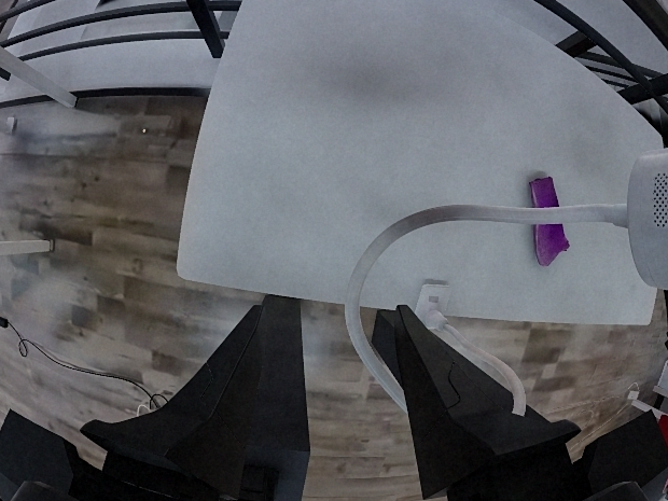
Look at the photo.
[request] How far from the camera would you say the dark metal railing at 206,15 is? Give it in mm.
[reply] 704 millimeters.
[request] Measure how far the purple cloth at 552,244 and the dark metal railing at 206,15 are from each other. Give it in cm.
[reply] Just about 109.9 centimeters.
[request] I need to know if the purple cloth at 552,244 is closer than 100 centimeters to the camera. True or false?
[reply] True
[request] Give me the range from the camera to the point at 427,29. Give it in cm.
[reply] 41.3 centimeters from the camera.
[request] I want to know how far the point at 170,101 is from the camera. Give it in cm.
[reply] Roughly 107.9 centimeters from the viewpoint.
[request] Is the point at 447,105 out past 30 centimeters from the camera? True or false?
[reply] True
